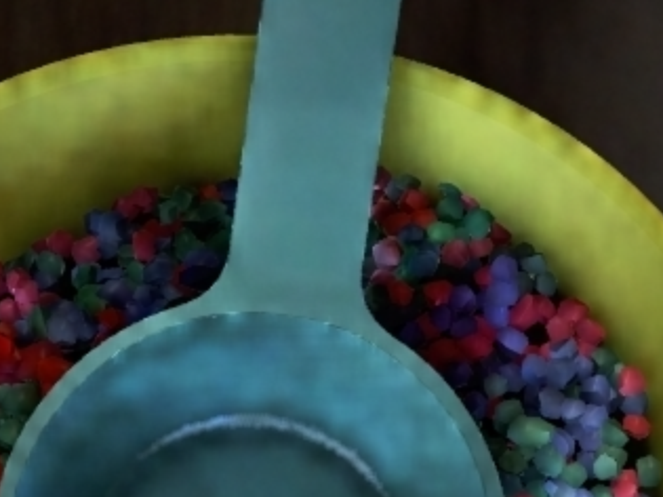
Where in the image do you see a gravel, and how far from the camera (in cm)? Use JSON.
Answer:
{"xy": [516, 447], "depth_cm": 63.0}

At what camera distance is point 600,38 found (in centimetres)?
71.0

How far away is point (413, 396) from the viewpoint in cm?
62.2

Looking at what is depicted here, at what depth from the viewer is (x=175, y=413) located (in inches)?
25.11

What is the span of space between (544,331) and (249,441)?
53 mm

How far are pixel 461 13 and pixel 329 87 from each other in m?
0.092

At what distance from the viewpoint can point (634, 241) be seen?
0.622 metres

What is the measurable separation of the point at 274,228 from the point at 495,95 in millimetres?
43

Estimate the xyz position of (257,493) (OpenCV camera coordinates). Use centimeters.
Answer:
(-1.2, 4.1, 64.0)

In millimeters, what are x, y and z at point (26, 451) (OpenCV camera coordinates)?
(-48, 32, 607)

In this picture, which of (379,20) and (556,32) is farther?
(556,32)

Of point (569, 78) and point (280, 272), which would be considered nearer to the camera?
point (280, 272)

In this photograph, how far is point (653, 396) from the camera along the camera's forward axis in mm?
629

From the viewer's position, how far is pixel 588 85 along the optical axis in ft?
2.316

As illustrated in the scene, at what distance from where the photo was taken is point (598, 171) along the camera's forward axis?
0.621 metres

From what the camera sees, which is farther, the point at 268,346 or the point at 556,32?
the point at 556,32

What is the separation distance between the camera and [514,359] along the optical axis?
2.084 feet
